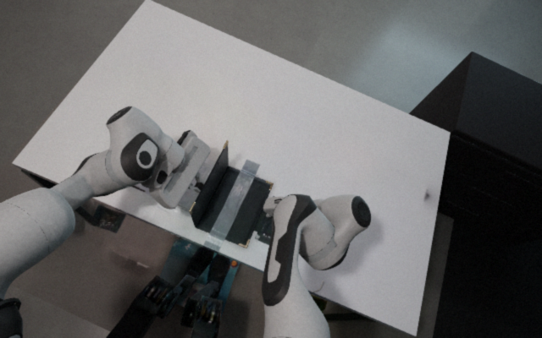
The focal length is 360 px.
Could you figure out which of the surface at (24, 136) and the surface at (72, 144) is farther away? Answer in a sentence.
The surface at (24, 136) is the farther one.
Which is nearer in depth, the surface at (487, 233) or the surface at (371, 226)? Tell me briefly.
The surface at (371, 226), it seems.
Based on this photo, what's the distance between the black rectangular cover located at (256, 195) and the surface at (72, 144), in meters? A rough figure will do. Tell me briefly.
0.6 m or so.
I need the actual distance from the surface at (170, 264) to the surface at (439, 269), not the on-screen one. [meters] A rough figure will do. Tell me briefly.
Roughly 1.4 m.
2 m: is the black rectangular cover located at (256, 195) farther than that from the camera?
no
